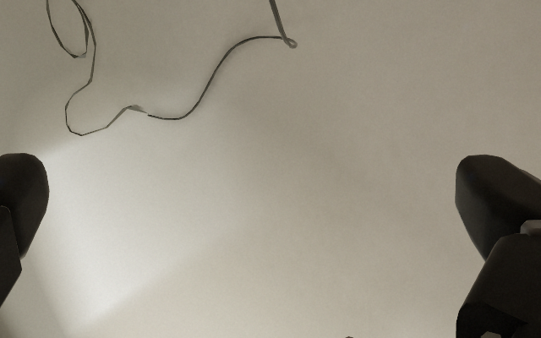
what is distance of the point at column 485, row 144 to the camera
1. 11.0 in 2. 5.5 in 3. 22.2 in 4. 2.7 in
3
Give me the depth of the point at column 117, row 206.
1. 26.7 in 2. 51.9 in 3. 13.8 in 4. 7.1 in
2
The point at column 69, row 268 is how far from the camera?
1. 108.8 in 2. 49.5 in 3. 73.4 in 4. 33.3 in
3
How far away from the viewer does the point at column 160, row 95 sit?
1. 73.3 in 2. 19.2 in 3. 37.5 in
3
